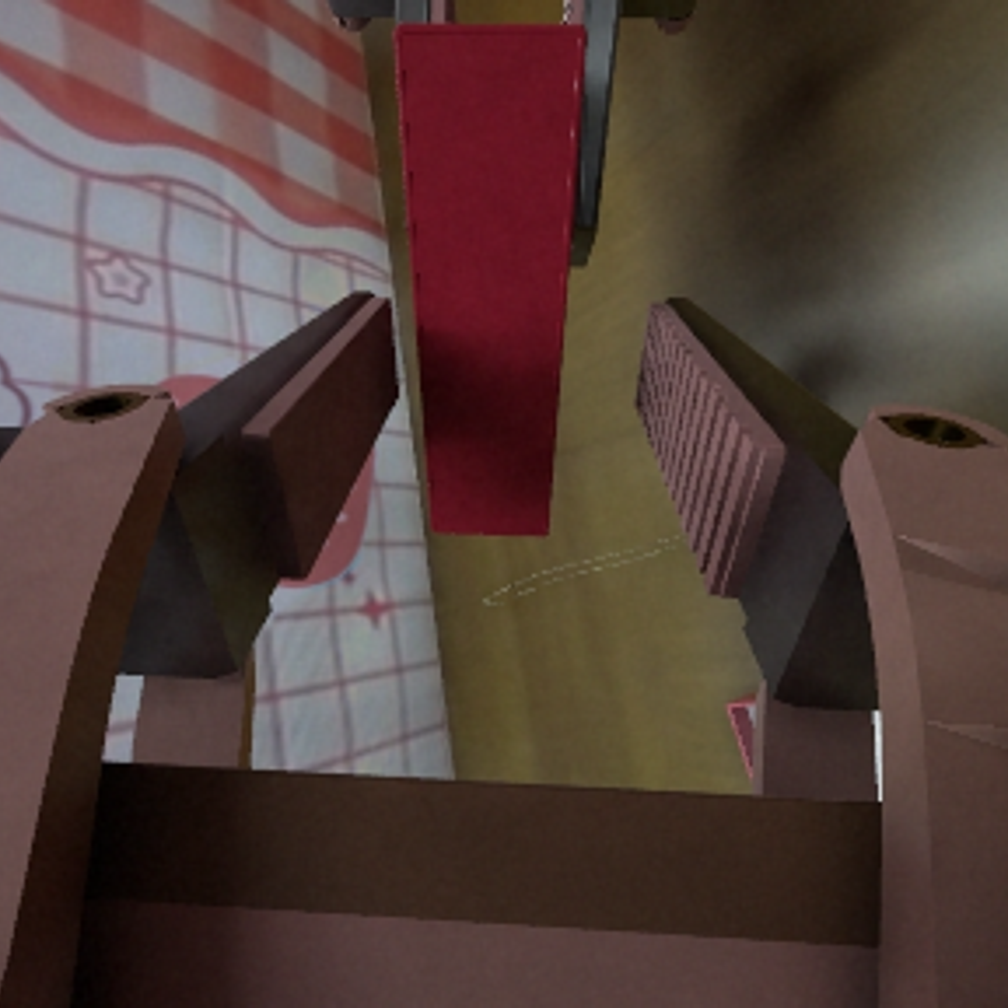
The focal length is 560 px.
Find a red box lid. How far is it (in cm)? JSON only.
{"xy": [495, 341], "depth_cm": 9.3}
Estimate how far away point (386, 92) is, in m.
0.439
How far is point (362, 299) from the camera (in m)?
0.097
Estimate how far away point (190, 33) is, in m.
0.348
